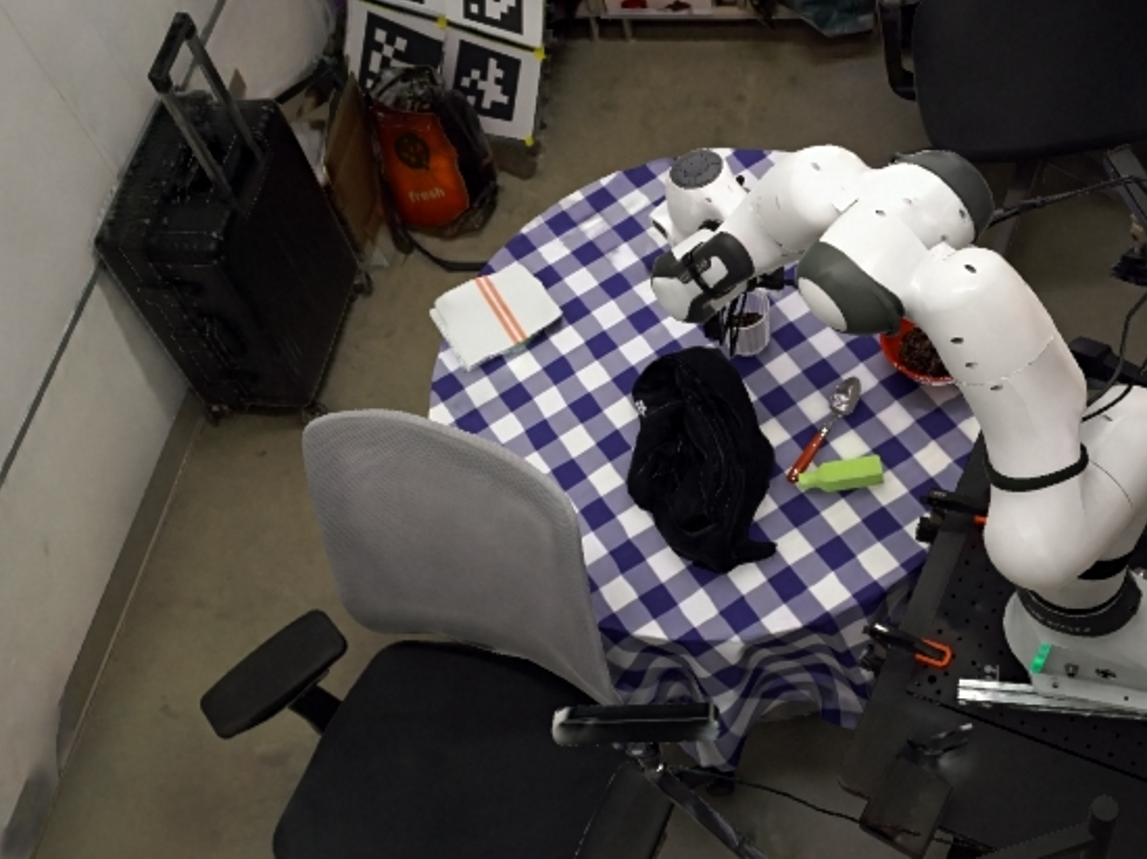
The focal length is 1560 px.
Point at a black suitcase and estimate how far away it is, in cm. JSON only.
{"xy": [247, 295], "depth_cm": 311.7}
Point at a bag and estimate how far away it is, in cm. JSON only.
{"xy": [436, 124], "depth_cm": 344.0}
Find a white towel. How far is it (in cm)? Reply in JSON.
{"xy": [486, 303], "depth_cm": 256.4}
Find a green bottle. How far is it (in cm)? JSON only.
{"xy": [860, 478], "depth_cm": 222.5}
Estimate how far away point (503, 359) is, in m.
2.531
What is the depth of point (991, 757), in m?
1.847
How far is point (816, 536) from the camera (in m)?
2.220
